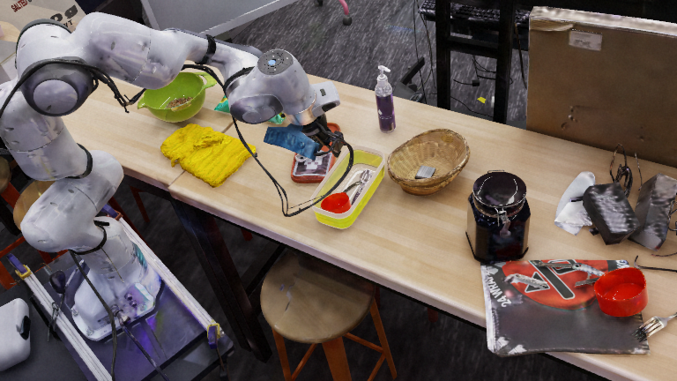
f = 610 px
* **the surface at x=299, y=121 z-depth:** 1.33 m
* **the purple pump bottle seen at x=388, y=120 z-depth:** 1.67 m
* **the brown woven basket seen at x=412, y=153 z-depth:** 1.57 m
